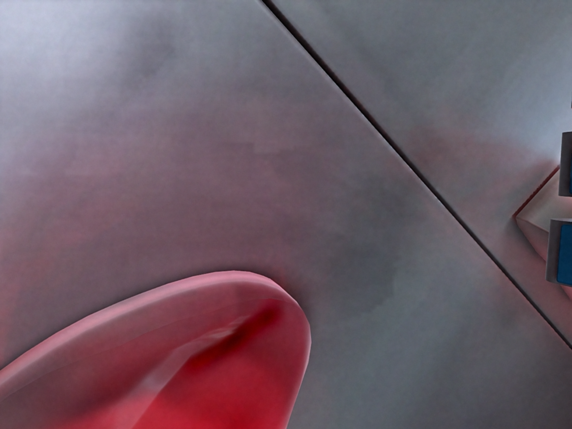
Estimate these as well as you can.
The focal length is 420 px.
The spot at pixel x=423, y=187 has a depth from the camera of 10 inches.
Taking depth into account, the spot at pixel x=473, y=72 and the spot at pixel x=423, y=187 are 3 inches apart.
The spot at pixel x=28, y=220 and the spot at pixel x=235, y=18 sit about 5 inches from each other.
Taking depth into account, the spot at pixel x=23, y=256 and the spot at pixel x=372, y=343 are 8 inches apart.
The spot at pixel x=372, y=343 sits 11 inches from the camera.
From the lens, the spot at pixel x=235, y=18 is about 7 inches away.
